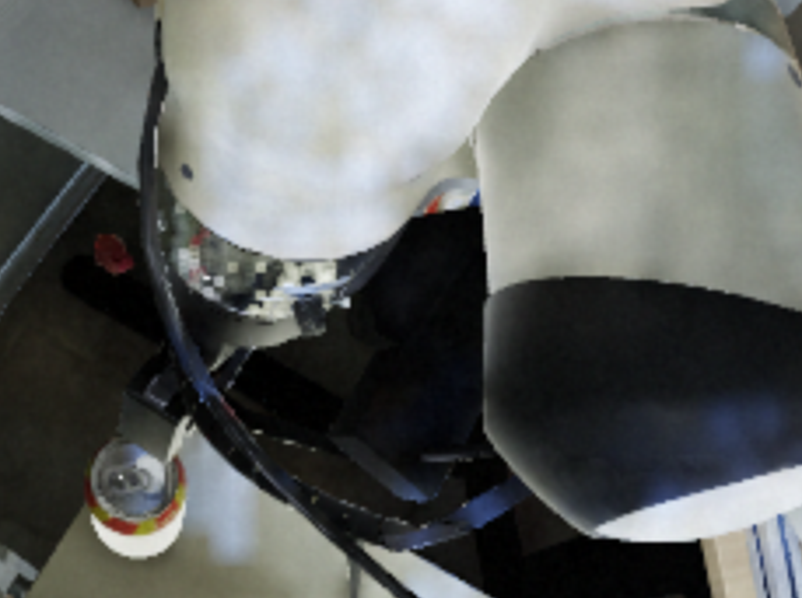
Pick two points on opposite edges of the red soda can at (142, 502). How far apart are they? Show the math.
Physical size ≈ 6.5 cm
Edges: (84, 480), (181, 517)
Size in the image = √((181 - 84)² + (517 - 480)²) = 104 px
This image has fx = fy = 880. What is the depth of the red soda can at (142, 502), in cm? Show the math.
Distance from the camera = focal length × physical size / size in the image = 880 × 6.5 / 104 = 55.0 cm
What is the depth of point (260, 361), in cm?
153.0
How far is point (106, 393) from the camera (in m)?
1.48
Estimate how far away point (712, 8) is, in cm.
18.6
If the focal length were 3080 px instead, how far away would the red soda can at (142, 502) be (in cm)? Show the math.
Distance from the camera = focal length × physical size / size in the image = 3080 × 6.5 / 104 = 192.5 cm
